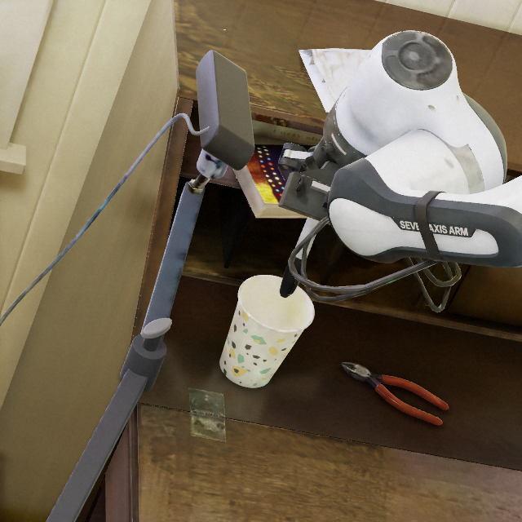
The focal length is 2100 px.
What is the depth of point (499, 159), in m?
1.990
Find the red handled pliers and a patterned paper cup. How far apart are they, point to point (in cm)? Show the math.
Red handled pliers: at (363, 374), depth ≈ 244.5 cm
Patterned paper cup: at (252, 331), depth ≈ 231.6 cm
Difference across the image ≈ 14.0 cm
Depth difference = 244.5 − 231.6 = 12.9 cm
Straight-line distance = √(difference across the image² + depth difference²) = √(14.0² + 12.9²) = 19.0 cm
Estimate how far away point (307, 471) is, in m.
2.315
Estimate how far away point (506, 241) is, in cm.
182.0
